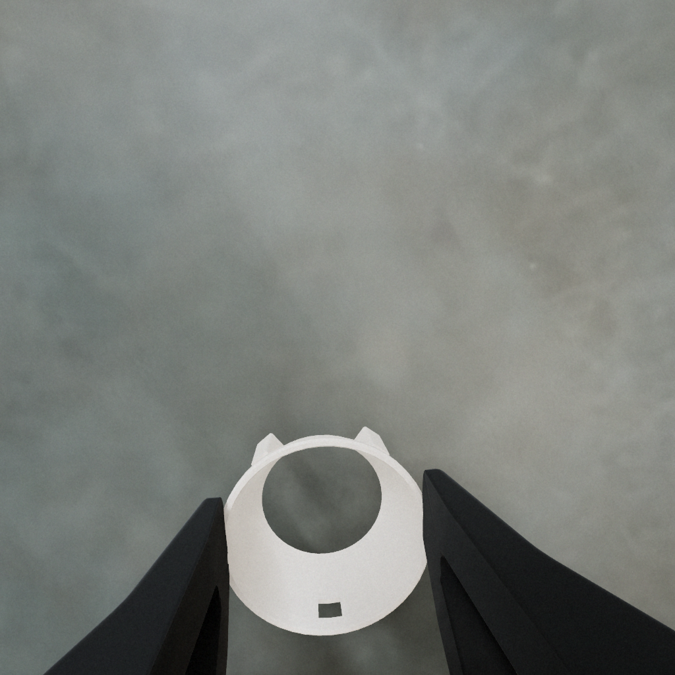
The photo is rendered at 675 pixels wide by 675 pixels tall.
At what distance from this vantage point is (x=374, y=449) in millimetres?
110

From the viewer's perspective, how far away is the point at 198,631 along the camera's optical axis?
0.084 meters

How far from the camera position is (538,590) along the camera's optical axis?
0.068 meters

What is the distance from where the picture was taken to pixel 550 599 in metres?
0.067

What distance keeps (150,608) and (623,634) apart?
52 mm

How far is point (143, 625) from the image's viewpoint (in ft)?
0.232

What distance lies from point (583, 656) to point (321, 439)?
0.059 m

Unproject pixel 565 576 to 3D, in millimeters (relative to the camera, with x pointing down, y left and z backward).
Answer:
(27, -26, -71)

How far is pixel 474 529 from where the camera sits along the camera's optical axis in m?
0.084

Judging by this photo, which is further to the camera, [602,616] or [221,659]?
[221,659]

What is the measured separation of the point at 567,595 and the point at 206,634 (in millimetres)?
58

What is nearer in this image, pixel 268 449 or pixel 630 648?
pixel 630 648

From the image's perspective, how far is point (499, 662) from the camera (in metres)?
0.093

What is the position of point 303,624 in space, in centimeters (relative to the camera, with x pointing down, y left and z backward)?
(5.4, 0.6, -11.6)

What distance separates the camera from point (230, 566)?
113 millimetres

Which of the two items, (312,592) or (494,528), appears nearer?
(494,528)

